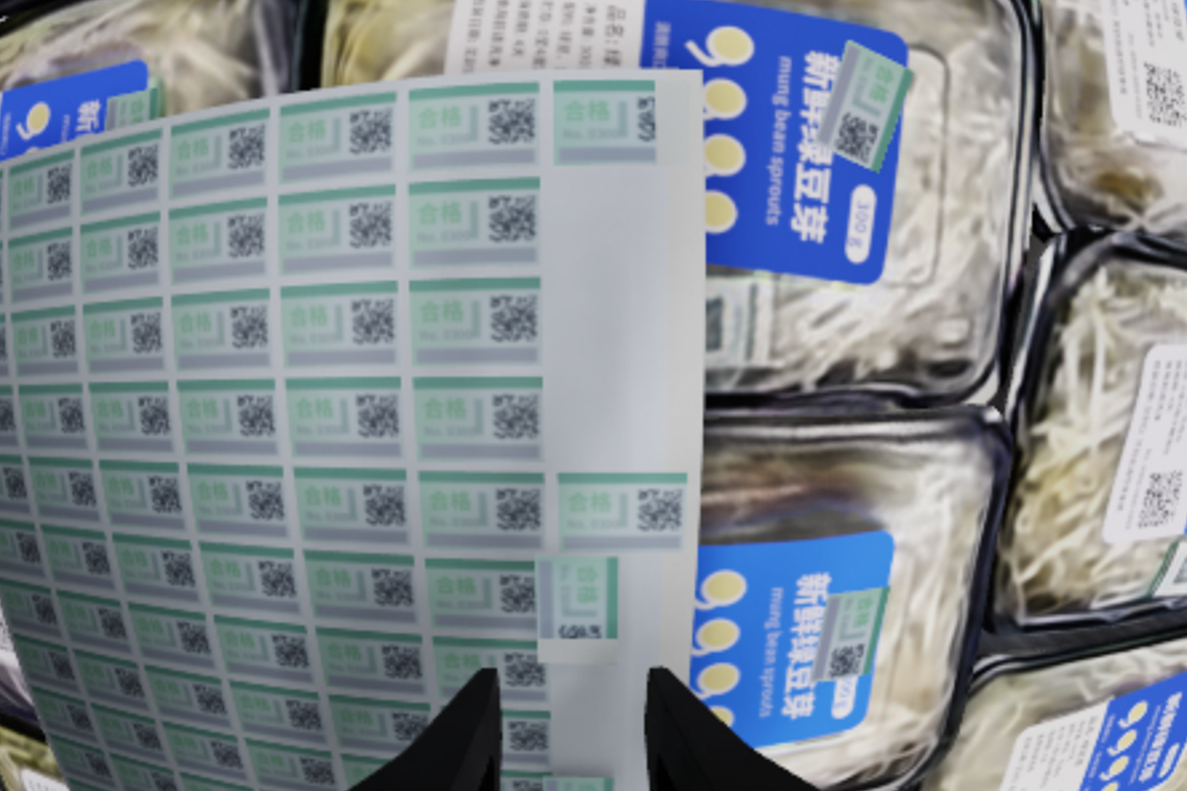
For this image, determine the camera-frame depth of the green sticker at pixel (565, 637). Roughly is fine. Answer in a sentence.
The z-distance from the camera to the green sticker at pixel (565, 637) is 14 cm.
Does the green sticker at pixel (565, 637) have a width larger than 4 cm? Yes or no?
no
